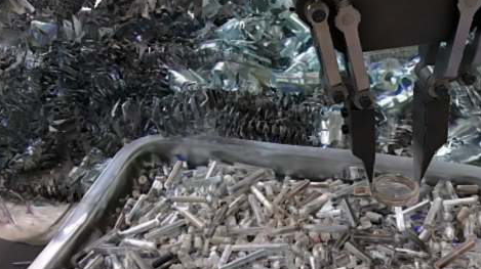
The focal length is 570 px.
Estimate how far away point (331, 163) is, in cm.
36.4
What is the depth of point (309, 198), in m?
0.350
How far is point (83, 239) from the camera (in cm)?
33.6
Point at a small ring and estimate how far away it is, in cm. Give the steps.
Pixel: (393, 178)
Edges: (373, 189), (419, 191)
Span in pixels = sqrt((419 - 373)**2 + (191 - 189)**2) = 46 px
Actual span ~ 2.3 cm
Distance from the camera = focal length * actual span / span in pixels = 570 * 2.3 / 46 = 28.5 cm
